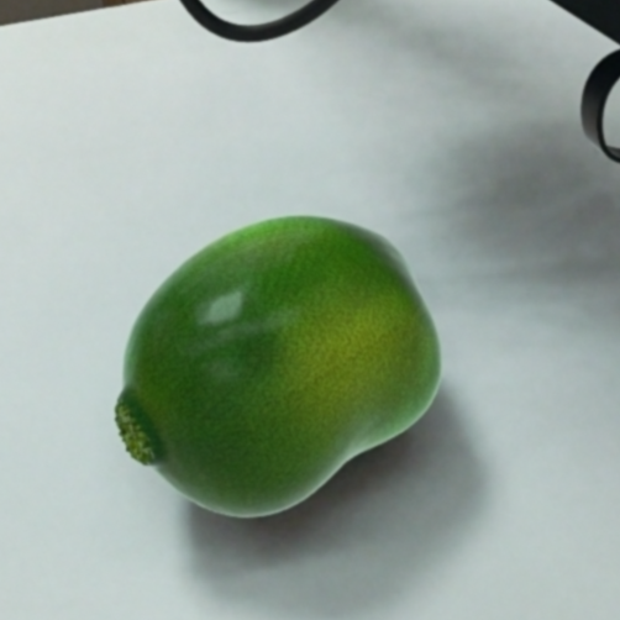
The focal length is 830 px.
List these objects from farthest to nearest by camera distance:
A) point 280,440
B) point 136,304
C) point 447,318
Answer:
point 136,304, point 447,318, point 280,440

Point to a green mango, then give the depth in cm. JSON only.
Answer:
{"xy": [263, 419], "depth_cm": 17.2}

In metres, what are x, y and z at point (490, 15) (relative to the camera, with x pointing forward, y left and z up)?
(0.461, -0.101, 0.164)

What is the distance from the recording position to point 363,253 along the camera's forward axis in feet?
0.637

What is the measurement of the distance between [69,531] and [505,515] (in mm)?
110

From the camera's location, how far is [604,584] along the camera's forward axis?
189mm

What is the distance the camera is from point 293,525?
209mm

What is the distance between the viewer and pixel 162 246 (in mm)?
313

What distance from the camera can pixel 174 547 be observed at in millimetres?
207

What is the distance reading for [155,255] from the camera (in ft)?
1.012

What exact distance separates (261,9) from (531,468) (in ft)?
1.247

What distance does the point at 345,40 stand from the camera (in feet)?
1.491

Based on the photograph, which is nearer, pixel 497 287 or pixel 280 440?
pixel 280 440

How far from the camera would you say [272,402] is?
0.562ft

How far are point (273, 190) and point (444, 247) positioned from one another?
0.080 meters

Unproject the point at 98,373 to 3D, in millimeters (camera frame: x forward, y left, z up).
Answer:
(260, 67, -20)

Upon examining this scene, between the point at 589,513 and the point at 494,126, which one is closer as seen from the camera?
the point at 589,513

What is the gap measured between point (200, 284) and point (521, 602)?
10.0 cm
